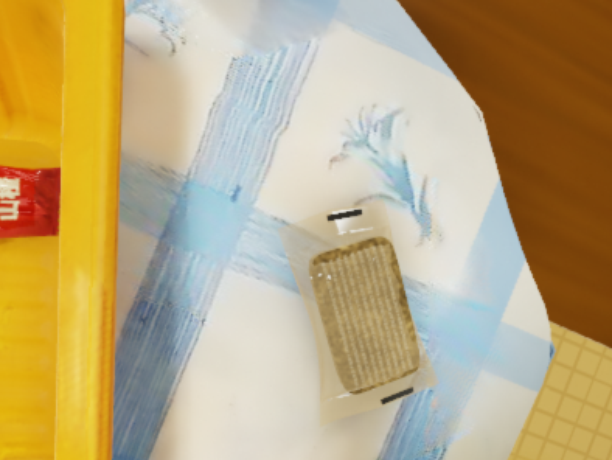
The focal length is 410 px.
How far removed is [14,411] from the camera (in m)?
0.155

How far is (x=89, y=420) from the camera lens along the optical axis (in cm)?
9.9

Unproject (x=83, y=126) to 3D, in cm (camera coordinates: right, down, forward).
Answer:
(-5.3, -2.3, 10.4)

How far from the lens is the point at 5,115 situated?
0.522 feet

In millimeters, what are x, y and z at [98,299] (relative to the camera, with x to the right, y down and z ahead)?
(-50, 18, 101)

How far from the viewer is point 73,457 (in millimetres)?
99

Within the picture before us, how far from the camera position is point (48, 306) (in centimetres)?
15.9

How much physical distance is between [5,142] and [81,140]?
82 mm

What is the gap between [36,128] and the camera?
16.4 cm

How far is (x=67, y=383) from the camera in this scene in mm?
100

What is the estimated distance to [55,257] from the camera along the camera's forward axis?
161 millimetres

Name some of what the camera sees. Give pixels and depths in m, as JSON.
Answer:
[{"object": "ridged rectangular snack", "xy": [364, 289], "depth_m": 0.155}, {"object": "small red candy", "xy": [19, 209], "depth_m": 0.144}]
